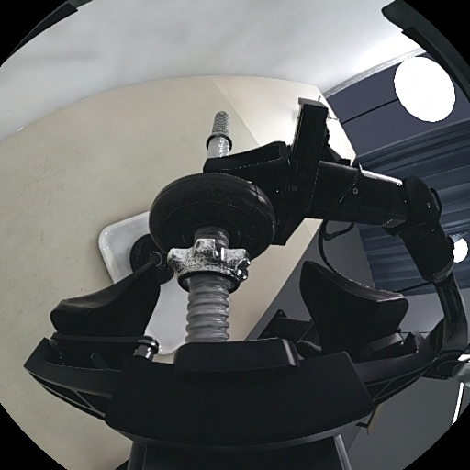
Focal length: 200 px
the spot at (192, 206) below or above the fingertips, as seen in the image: above
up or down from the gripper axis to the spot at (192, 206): up
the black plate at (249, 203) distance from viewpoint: 114 mm
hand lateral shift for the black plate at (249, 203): right by 11 mm
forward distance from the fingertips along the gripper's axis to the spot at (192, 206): 11 mm
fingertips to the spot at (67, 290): left by 281 mm, then down by 108 mm, then forward by 103 mm
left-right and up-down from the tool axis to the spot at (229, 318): left by 2 mm, then down by 268 mm
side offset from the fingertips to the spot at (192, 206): left by 22 mm
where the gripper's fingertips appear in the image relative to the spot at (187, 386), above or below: above
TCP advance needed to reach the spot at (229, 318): 234 mm
